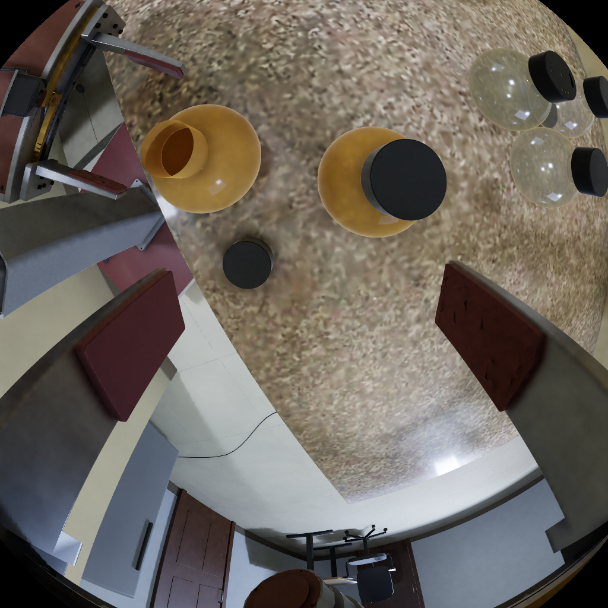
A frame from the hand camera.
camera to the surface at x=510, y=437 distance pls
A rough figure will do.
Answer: Around 38cm.
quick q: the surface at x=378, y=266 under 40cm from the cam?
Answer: Yes.
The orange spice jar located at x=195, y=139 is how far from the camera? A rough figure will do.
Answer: Around 11cm.
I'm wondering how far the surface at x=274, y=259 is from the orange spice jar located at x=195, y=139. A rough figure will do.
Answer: Around 13cm.
